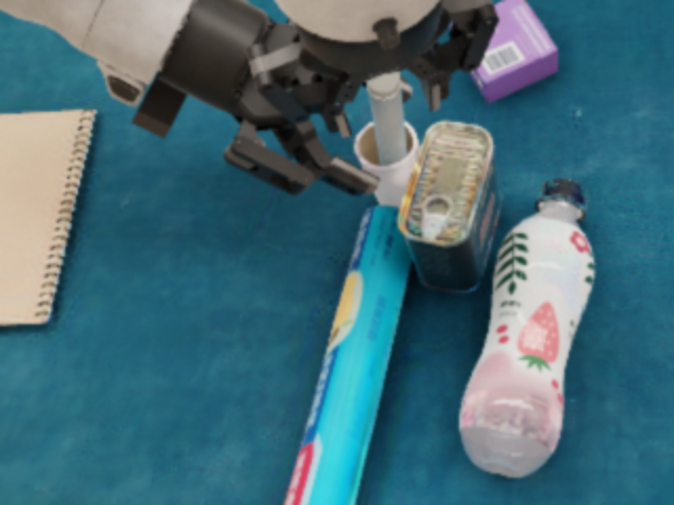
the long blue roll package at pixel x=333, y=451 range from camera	61.7 cm
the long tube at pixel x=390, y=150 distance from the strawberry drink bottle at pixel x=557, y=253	13.6 cm
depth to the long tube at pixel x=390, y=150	62.8 cm
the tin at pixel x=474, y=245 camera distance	64.5 cm
